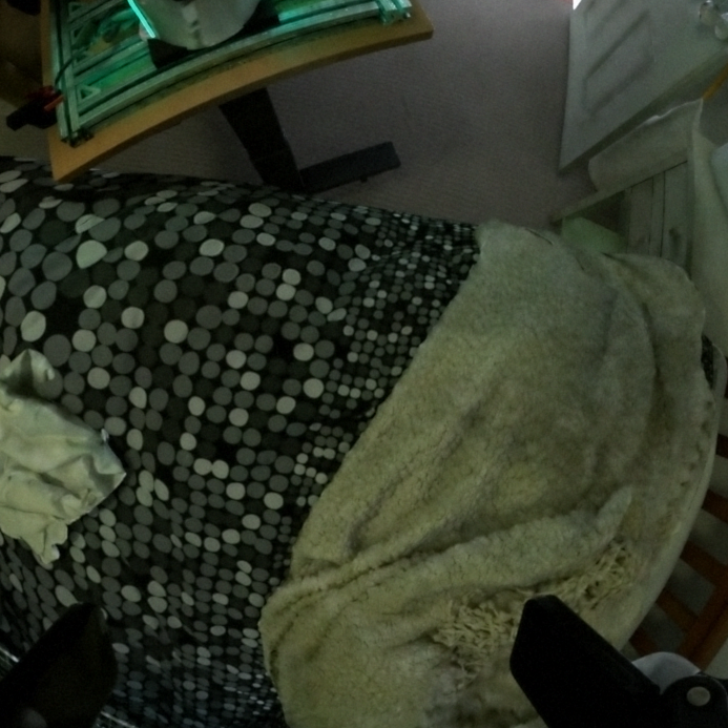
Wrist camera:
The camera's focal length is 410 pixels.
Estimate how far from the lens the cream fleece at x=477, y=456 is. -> 43.8 centimetres
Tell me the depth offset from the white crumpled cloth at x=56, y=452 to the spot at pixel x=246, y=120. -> 13.5 centimetres
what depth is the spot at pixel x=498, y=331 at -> 46.8 centimetres
